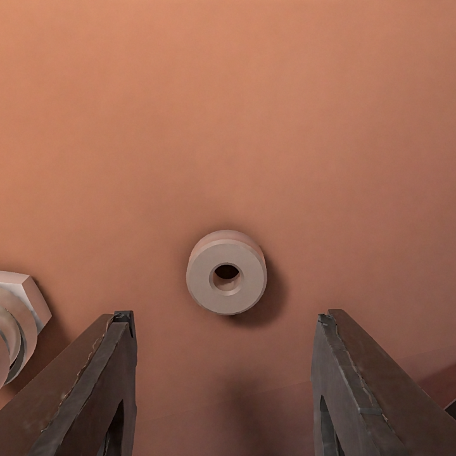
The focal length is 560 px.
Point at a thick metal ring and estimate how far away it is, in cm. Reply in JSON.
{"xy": [216, 299], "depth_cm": 11.8}
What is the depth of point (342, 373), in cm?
6.9
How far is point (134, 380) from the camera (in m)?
0.09
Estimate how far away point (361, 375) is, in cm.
6.8
